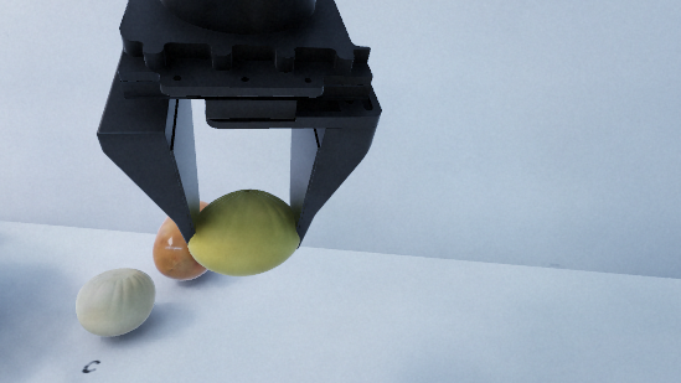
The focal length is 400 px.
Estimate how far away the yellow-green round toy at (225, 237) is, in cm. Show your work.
True size ~ 4.7 cm
Edge pixels: (188, 247), (293, 220)
Size in pixels = sqrt((293 - 188)**2 + (247 - 220)**2) = 108 px
Depth = focal length * true size / size in pixels = 400 * 4.7 / 108 = 17.4 cm
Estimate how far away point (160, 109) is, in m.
0.137
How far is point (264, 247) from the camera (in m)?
0.169
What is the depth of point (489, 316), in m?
0.309
